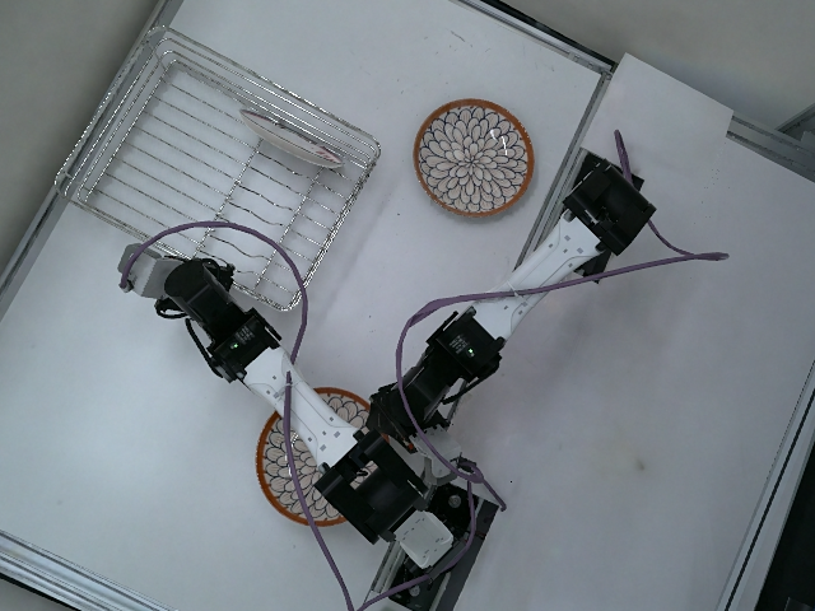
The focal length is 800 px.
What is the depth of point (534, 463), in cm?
130.9
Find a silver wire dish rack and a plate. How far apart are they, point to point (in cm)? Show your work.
Silver wire dish rack: pixel (310, 274), depth ≈ 123.7 cm
Plate: pixel (494, 168), depth ≈ 136.9 cm
Difference in the image plane ≈ 35.0 cm
Depth difference = 136.9 - 123.7 = 13.2 cm
Distance = √(difference in the image plane² + depth difference²) = √(35.0² + 13.2²) = 37.4 cm
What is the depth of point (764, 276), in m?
1.40
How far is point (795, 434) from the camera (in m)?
1.35
